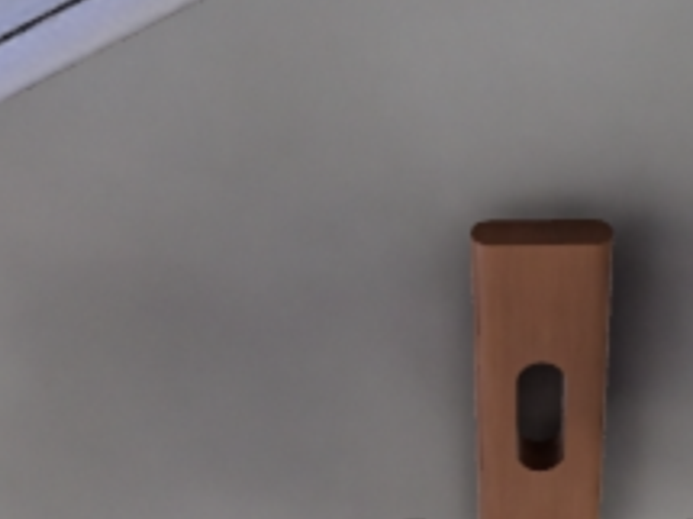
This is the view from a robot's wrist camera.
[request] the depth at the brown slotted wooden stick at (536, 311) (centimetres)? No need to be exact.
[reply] 21
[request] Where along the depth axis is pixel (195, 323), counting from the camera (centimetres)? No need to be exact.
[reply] 24
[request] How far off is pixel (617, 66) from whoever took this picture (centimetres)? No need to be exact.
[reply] 19
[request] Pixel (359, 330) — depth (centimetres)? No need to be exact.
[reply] 23
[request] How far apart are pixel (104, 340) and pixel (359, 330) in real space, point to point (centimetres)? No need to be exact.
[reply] 6
